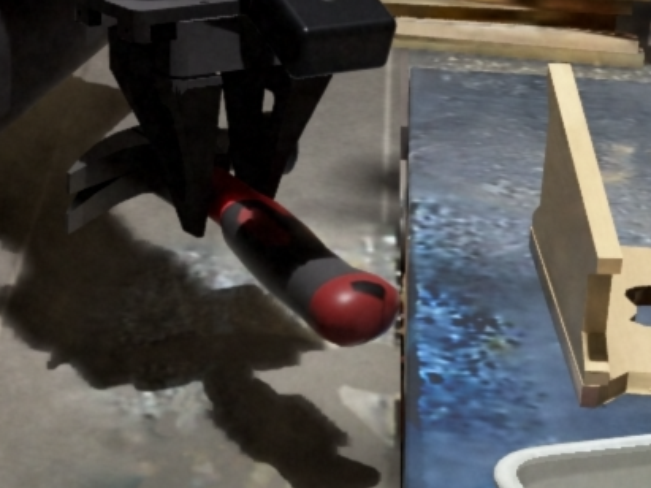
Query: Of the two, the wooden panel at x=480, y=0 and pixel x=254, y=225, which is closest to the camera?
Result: Pixel x=254, y=225 is nearer the lens.
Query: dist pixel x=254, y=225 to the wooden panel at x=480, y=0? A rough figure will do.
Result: My estimate is 0.49 m.
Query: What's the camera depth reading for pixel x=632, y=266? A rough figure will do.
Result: 1.19 m from the camera.
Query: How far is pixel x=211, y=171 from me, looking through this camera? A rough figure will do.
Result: Approximately 1.07 m.
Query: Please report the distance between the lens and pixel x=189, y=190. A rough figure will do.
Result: Roughly 1.08 m from the viewpoint.
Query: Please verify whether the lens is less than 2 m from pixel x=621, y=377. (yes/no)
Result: yes
